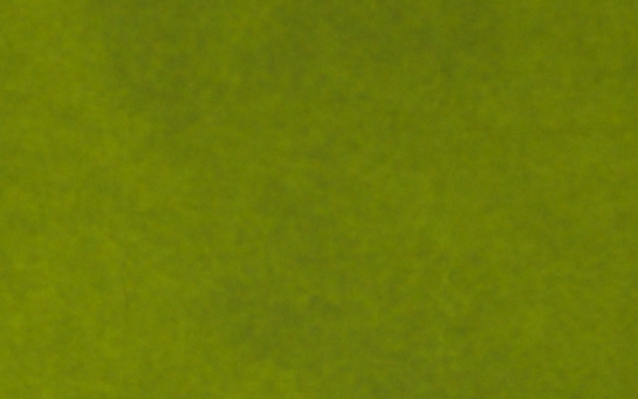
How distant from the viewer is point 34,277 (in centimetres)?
27.5

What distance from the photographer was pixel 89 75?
0.885 ft

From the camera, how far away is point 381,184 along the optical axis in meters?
0.279

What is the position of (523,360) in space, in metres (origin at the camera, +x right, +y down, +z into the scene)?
(0.047, 0.037, 0.287)

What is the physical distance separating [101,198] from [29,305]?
0.030m

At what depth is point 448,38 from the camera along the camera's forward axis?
276mm

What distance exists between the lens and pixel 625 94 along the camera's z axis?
281mm

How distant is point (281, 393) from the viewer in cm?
28.4

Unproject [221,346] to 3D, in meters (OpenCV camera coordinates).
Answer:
(-0.022, 0.034, 0.281)

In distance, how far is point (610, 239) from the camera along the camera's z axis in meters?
0.285

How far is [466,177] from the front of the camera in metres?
0.280

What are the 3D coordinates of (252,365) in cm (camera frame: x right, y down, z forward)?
(-1.5, 3.8, 28.2)

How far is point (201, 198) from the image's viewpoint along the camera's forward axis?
0.276 m

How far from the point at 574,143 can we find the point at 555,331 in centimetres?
4.3
